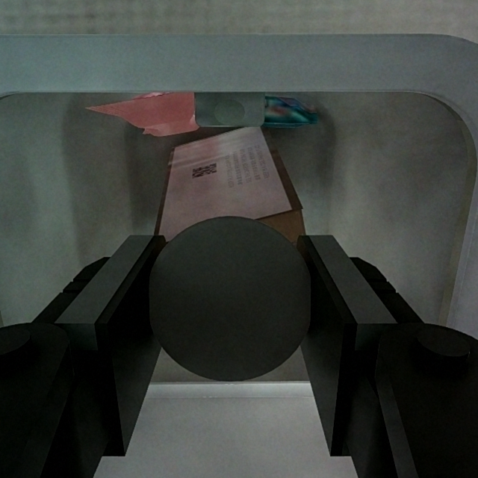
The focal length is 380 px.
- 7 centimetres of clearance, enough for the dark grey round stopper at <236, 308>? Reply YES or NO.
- YES
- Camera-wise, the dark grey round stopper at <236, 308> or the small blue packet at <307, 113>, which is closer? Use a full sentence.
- Of the dark grey round stopper at <236, 308> and the small blue packet at <307, 113>, nearest the camera position is the dark grey round stopper.
